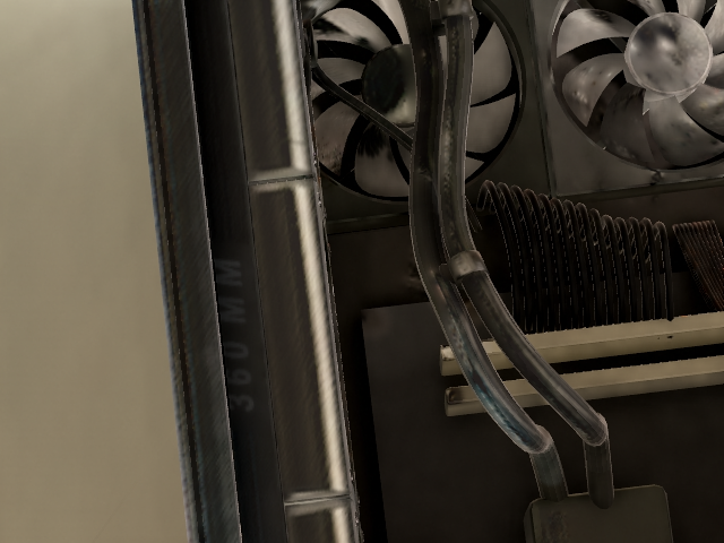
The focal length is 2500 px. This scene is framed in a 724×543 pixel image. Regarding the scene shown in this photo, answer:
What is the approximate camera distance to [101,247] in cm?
117.9

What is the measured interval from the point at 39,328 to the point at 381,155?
7.37 inches

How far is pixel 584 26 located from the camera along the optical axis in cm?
112.6

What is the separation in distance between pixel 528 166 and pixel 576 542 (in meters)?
0.19

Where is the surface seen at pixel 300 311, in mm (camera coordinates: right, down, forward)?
(-23, 15, 915)

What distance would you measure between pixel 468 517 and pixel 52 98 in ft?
0.99

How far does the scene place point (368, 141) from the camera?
112.4 cm

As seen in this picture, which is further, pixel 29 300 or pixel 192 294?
pixel 29 300

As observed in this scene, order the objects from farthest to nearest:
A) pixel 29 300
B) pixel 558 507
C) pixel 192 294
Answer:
pixel 29 300
pixel 558 507
pixel 192 294

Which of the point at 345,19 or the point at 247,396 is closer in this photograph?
the point at 247,396

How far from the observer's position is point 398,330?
3.500 ft

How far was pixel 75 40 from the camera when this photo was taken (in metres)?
1.20

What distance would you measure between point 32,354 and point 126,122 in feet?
0.39

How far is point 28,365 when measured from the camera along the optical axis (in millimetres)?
1170

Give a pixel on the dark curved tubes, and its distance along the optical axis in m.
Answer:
(558, 391), 0.927 m

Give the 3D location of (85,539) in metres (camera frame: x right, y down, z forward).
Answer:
(-0.128, 0.124, 1.155)

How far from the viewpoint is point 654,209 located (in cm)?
108.3

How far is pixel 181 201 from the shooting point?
900mm
